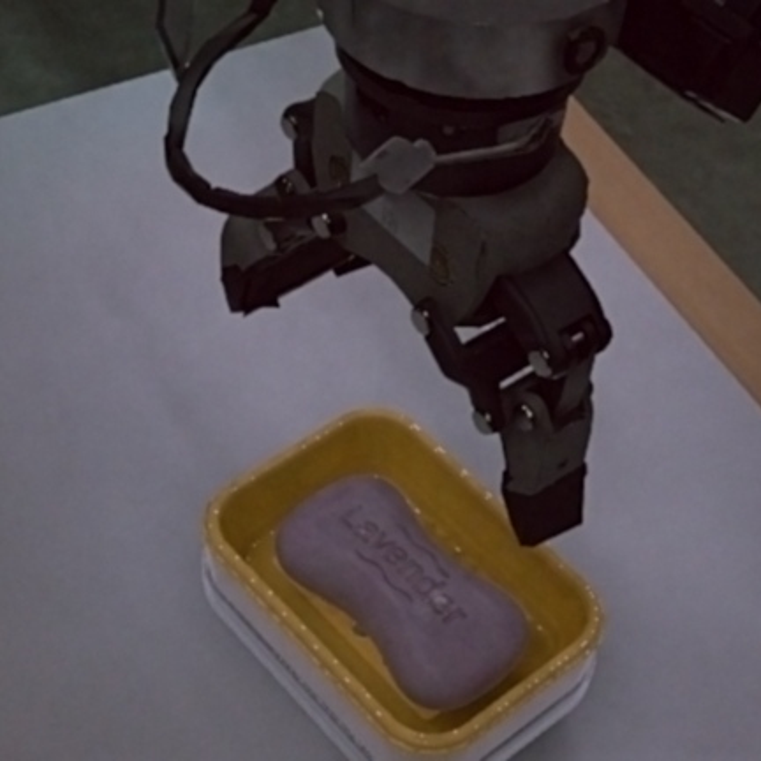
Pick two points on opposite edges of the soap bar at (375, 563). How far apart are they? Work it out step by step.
Physical span ≈ 9.5 cm
Opposite edges: (308, 496), (496, 685)
Span in pixels = √((496 − 308)² + (685 − 496)²) = 267 px
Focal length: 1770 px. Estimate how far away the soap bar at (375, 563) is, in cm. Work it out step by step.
Depth = focal length × physical span / span in pixels = 1770 × 9.5 / 267 = 63.0 cm
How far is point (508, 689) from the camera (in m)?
0.607
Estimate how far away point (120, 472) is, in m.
0.686
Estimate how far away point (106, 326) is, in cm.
73.5
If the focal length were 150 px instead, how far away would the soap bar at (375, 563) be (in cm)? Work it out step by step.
Depth = focal length × physical span / span in pixels = 150 × 9.5 / 267 = 5.3 cm
